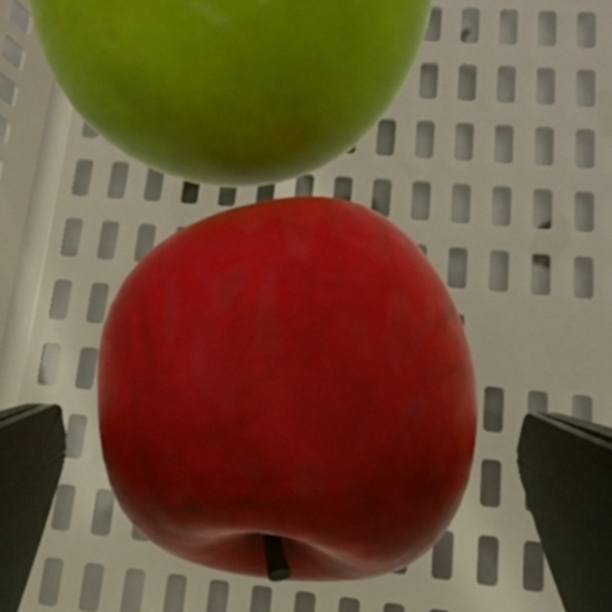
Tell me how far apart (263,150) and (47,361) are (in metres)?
0.087

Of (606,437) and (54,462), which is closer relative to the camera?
(606,437)

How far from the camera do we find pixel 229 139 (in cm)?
13.0

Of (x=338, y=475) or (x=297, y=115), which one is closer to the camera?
(x=338, y=475)

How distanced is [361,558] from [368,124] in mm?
79

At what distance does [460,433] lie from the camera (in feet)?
0.384

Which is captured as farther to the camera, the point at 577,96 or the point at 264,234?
the point at 577,96

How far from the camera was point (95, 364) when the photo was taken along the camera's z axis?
18.3 centimetres

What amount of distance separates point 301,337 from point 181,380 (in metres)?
0.018

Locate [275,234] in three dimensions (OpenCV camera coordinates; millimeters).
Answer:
(-5, -11, 113)

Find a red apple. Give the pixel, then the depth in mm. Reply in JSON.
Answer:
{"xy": [332, 432], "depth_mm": 104}

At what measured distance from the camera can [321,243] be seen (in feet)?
0.370

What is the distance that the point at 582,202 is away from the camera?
0.184m

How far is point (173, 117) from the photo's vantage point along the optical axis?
12.6 centimetres

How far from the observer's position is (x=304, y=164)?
0.470ft

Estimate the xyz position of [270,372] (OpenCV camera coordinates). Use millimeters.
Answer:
(-5, 9, 104)

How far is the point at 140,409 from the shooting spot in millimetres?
108
